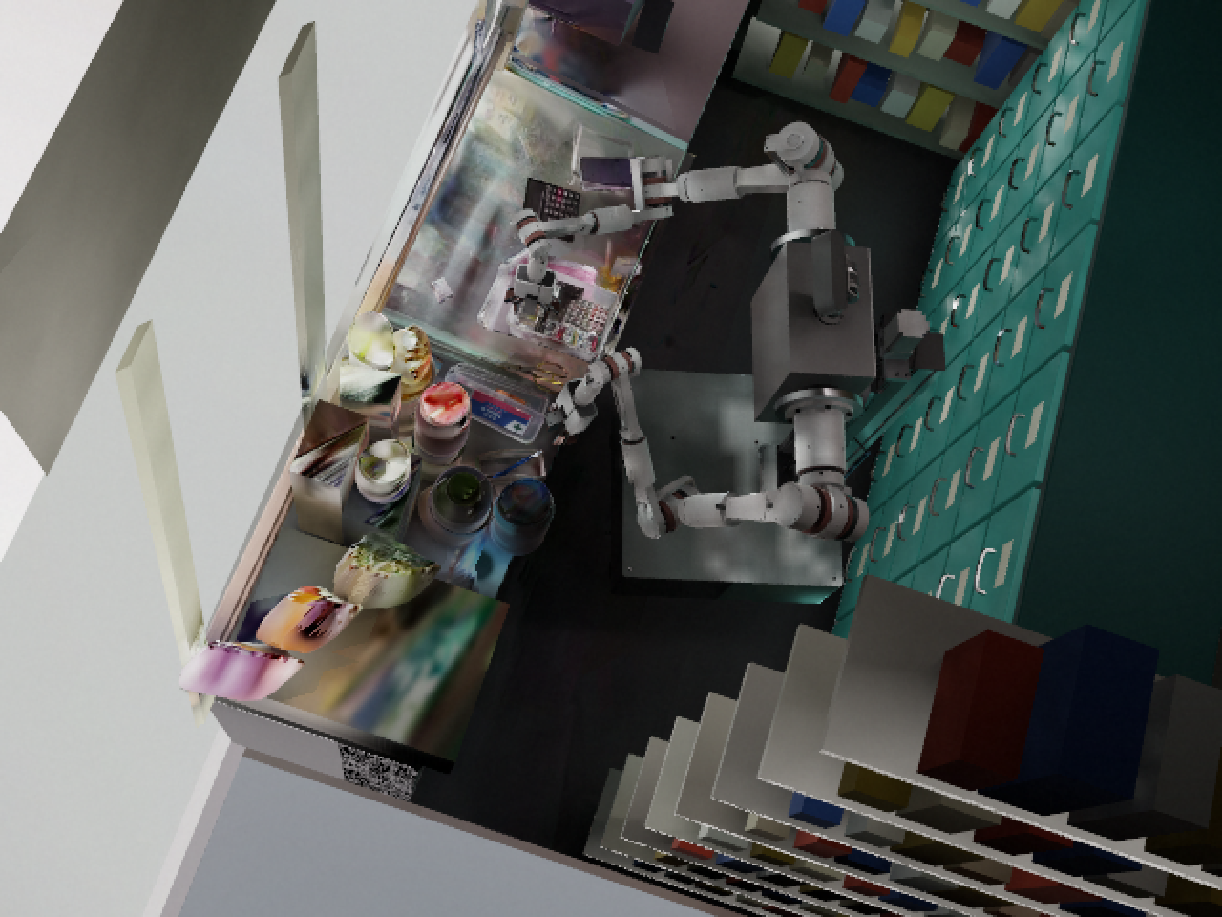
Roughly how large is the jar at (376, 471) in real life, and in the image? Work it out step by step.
Physical span ≈ 10.6 cm
Edges: (355, 471), (410, 471)
Apparent span = 410 − 355 = 55 px
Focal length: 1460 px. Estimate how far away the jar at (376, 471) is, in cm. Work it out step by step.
Depth = focal length × physical span / apparent span = 1460 × 10.6 / 55 = 281.4 cm
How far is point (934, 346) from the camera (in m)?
2.937
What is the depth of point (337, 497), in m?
2.829
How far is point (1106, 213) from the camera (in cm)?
295.9
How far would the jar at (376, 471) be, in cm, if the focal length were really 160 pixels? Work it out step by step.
Depth = focal length × physical span / apparent span = 160 × 10.6 / 55 = 30.8 cm
